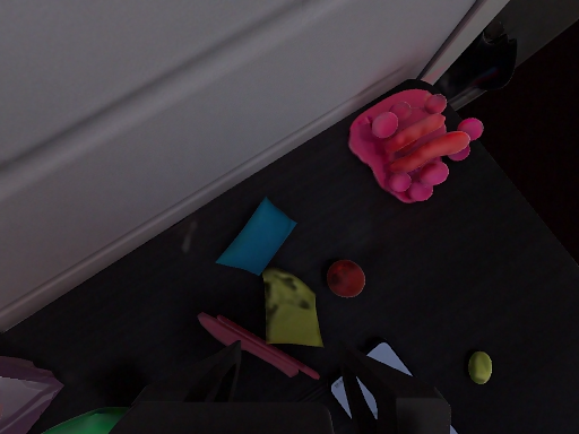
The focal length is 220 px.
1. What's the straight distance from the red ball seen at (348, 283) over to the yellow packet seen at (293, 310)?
A straight line from the red ball seen at (348, 283) to the yellow packet seen at (293, 310) would be 0.053 m long.
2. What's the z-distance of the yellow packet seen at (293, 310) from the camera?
From the viewpoint of this photo, the yellow packet seen at (293, 310) is 0.187 m away.
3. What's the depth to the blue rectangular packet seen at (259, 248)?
In camera coordinates, the blue rectangular packet seen at (259, 248) has a depth of 0.179 m.
